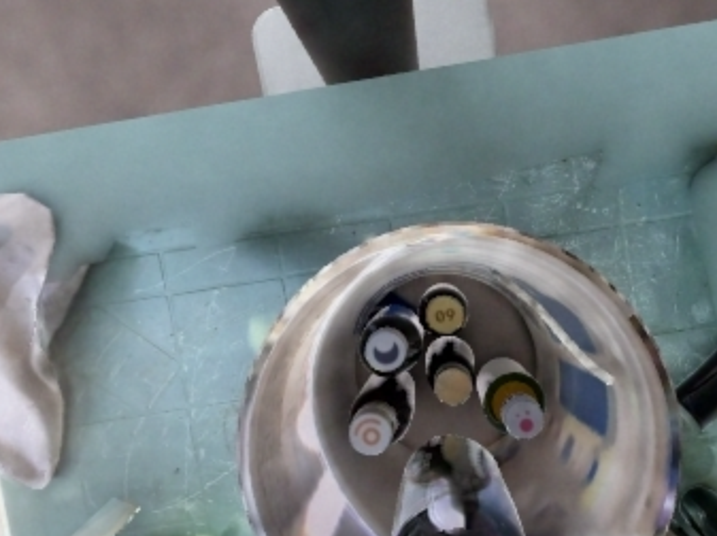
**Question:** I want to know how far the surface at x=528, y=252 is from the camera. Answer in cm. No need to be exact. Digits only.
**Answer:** 20

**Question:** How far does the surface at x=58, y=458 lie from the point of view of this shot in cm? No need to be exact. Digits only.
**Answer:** 48

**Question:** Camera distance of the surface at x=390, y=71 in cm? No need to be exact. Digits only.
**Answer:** 52

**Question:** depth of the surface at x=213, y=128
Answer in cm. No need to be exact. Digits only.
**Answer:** 47

